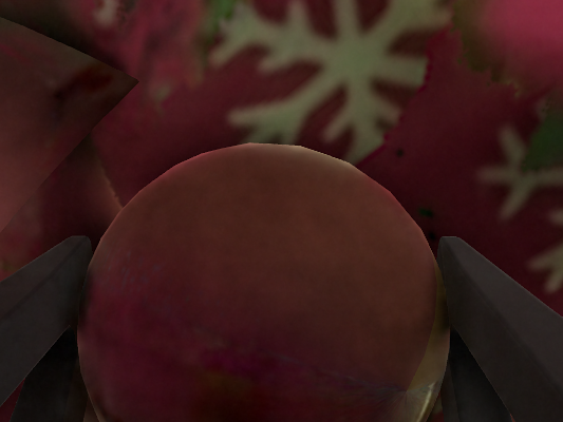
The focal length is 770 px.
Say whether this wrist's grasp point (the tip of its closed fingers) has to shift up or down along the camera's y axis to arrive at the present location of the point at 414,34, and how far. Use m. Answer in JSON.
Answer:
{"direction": "up", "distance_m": 0.037}

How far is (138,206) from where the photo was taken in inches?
4.06

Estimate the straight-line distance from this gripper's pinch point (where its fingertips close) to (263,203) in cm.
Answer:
2.9

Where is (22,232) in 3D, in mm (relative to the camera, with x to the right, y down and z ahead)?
(-46, 4, 137)

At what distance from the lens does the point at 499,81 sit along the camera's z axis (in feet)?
0.40

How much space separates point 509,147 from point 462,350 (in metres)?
0.04

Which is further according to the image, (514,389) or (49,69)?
(49,69)

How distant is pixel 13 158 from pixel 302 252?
0.06 meters

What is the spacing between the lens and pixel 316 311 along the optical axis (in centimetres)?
9.0

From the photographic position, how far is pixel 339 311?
90 mm

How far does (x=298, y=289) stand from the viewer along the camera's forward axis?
0.09 meters

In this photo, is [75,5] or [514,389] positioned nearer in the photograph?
[514,389]

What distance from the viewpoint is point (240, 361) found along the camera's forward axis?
0.09 metres

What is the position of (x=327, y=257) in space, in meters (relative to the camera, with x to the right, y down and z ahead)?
(0.006, 0.006, 0.092)

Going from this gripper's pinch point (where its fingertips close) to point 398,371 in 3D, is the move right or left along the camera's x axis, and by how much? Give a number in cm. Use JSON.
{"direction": "right", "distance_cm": 1.7}

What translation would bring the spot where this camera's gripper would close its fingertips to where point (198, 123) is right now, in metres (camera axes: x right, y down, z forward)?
(-0.011, -0.023, 0.004)

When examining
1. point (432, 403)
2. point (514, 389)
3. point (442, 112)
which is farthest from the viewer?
point (442, 112)

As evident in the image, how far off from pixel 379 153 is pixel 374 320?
43 mm

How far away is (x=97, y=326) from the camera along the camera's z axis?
9.8 centimetres

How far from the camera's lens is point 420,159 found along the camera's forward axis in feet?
0.42

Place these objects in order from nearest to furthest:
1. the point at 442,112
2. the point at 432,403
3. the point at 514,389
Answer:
the point at 514,389, the point at 432,403, the point at 442,112

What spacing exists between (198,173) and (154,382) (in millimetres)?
28

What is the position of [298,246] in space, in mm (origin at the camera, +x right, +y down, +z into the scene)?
(2, 4, 92)

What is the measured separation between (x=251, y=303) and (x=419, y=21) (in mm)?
55

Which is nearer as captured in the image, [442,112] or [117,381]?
[117,381]

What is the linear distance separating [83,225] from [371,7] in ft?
0.20

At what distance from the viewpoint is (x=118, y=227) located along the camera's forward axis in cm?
10.4
